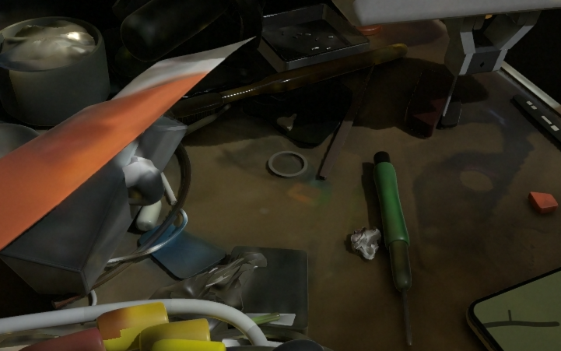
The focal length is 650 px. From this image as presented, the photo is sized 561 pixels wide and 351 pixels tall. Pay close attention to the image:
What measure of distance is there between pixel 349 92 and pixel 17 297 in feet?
0.818

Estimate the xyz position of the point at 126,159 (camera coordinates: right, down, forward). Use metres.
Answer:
(-0.073, -0.007, 0.309)

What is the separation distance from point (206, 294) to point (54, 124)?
0.178 meters

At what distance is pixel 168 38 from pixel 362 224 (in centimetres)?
17.0

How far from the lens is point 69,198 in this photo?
28.6 cm

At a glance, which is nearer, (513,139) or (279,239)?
(279,239)

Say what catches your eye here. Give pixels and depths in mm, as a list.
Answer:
- black flat scrap (330, 102): 437 mm
- green screwdriver (404, 282): 319 mm
- white cords (226, 311): 271 mm

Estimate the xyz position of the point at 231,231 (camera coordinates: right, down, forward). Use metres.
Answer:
(-0.027, 0.031, 0.355)

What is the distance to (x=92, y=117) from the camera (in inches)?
12.61

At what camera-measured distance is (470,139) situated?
1.388 ft

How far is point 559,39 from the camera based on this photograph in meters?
0.615

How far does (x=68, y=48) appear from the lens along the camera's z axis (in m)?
0.404

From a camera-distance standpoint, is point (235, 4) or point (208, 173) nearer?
point (208, 173)

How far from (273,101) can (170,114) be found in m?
0.070

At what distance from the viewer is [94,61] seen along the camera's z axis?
405 mm

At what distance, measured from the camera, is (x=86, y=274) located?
283 mm

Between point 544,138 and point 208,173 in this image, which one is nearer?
point 208,173

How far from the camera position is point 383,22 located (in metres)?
0.322
